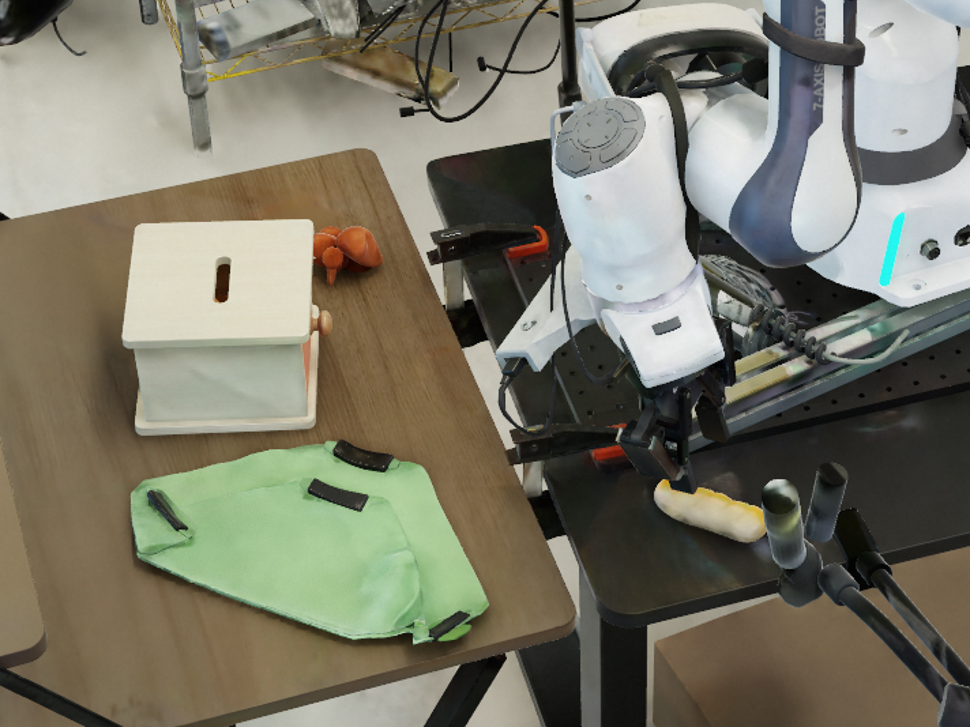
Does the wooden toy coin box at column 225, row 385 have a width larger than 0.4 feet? yes
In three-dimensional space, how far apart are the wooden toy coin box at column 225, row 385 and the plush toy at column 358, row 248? around 0.7 feet
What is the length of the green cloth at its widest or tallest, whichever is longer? around 1.0 feet
